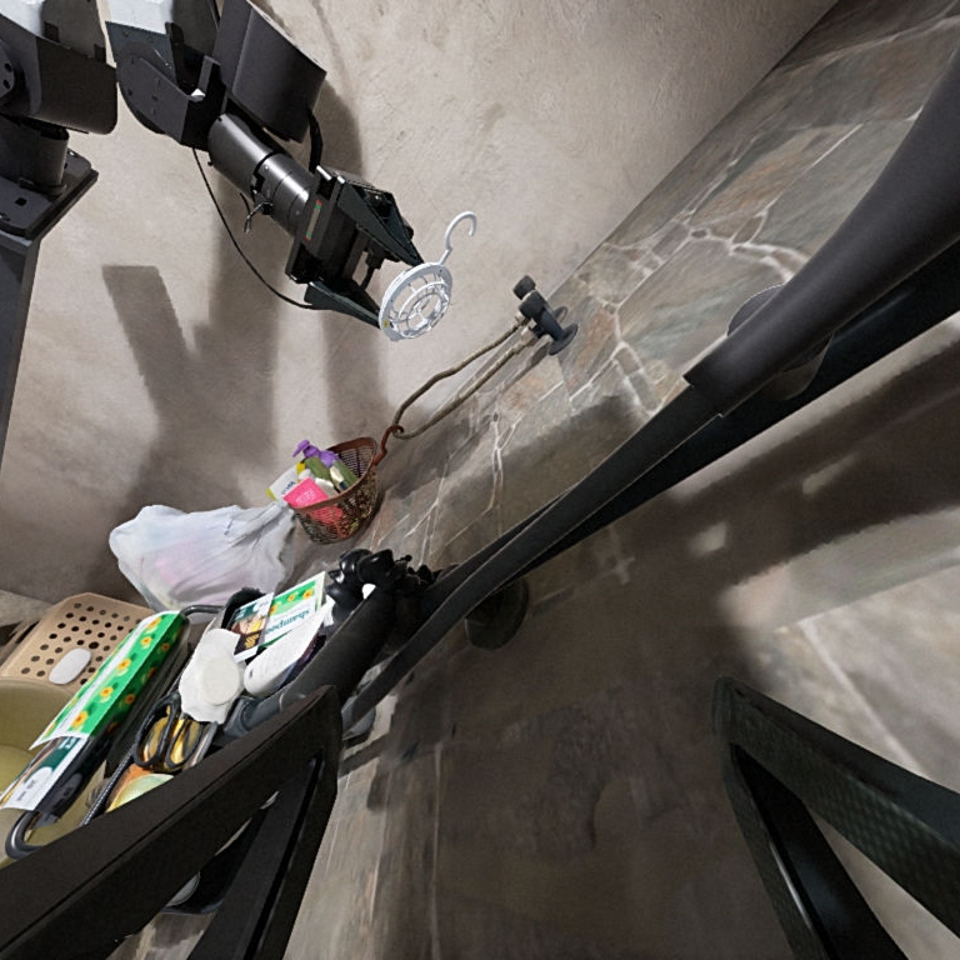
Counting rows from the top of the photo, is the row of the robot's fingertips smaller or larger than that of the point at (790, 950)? The row number is smaller for the robot's fingertips.
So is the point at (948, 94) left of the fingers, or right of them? With the gripper as reference, the point at (948, 94) sits to the right.
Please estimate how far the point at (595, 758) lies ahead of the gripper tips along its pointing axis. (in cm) Ignoring sideways offset, the point at (595, 758) is ahead of the fingertips along the gripper's pointing direction by 8.1 centimetres.
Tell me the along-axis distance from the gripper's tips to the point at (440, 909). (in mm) Along the tool axis, the point at (440, 909) sits beyond the tool tip by 73 millimetres.
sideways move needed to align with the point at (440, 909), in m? The arm's lateral step to align the jaws with the point at (440, 909) is 0.037 metres left.
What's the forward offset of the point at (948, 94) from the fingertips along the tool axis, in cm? The forward distance from the fingertips along the gripper's pointing direction to the point at (948, 94) is 4.2 centimetres.
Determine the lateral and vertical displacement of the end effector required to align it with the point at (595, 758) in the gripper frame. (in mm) To center the point at (595, 758) on the tool axis, the gripper moves 42 millimetres right and 108 millimetres down.
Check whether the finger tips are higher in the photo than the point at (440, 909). Yes.
